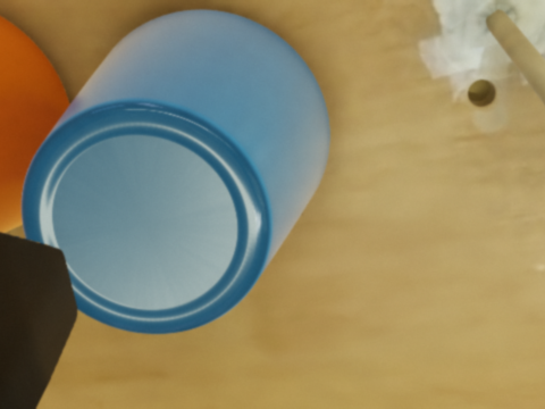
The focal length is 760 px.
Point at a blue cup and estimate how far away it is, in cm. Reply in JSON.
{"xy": [242, 155], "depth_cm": 15.9}
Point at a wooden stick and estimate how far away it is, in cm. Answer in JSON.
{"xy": [513, 34], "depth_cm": 20.7}
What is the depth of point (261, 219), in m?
0.162
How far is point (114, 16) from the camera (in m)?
0.230
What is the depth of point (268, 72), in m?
0.201
